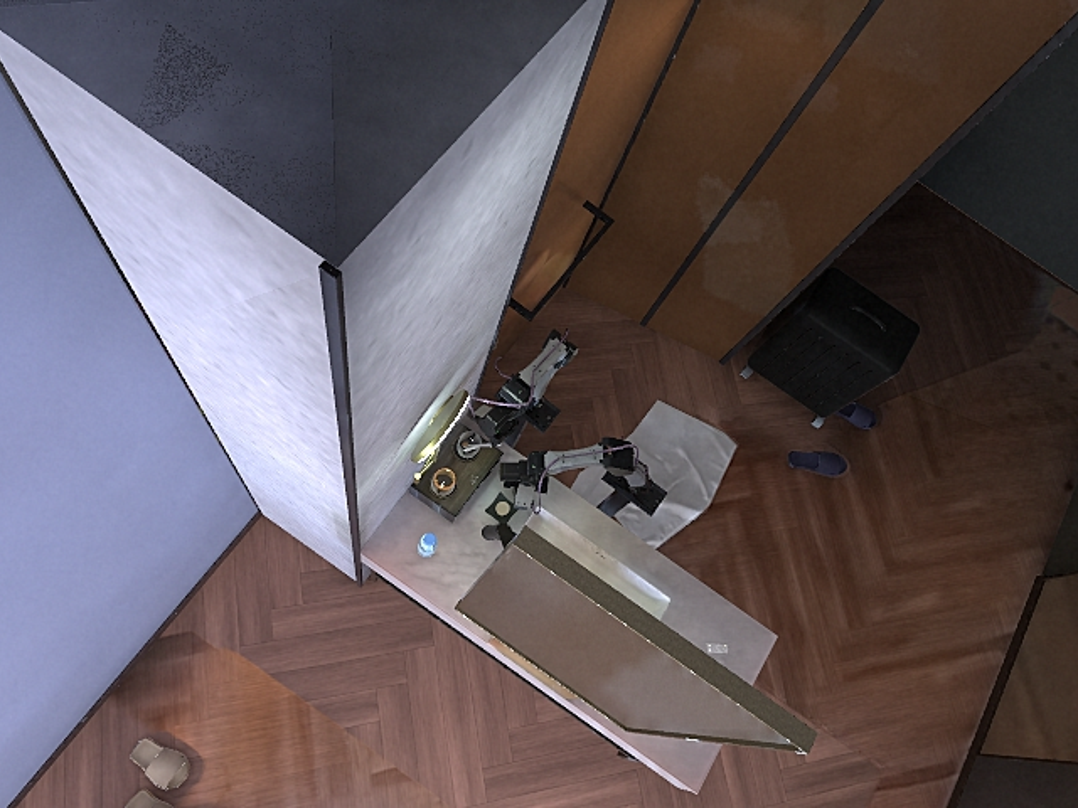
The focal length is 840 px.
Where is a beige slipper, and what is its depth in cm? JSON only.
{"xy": [164, 766], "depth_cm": 293.8}
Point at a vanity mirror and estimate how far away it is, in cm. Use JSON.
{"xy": [598, 621], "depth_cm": 152.8}
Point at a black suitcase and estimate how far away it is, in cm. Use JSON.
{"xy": [834, 330], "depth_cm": 339.8}
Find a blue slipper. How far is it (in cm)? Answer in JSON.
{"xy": [812, 462], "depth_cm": 391.3}
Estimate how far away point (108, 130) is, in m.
0.955
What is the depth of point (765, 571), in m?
3.706
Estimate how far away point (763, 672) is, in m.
3.555
